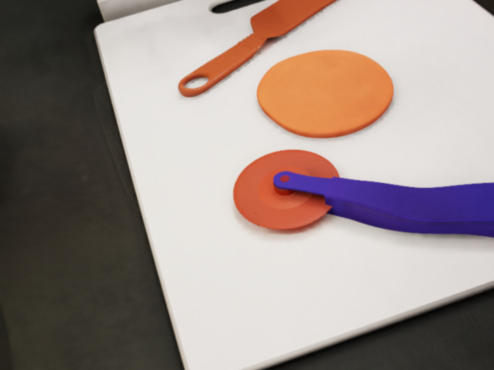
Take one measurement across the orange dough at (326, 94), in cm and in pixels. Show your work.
Actual span ≈ 8.7 cm
Opposite edges: (257, 94), (393, 94)
Span in the image = 393 - 257 = 136 px
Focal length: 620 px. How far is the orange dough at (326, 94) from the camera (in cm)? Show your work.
Depth = focal length × actual span / span in the image = 620 × 8.7 / 136 = 39.7 cm
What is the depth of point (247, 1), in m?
0.528
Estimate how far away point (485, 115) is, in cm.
36.6
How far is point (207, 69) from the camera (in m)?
0.445
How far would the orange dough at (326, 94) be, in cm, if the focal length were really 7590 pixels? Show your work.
Depth = focal length × actual span / span in the image = 7590 × 8.7 / 136 = 485.5 cm
